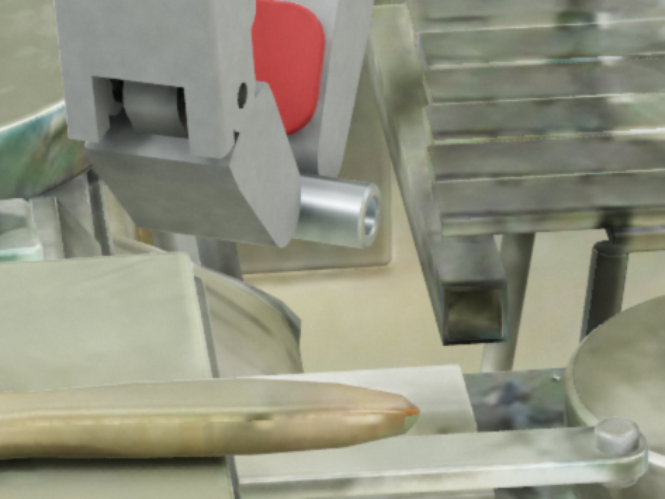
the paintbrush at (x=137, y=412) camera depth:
2.8 feet
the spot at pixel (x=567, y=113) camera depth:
5.7 feet
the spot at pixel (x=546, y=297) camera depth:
10.1 feet
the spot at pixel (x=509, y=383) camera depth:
4.0 feet
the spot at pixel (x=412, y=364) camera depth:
9.9 feet
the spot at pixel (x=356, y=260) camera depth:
10.2 feet
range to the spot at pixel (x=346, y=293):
10.2 feet
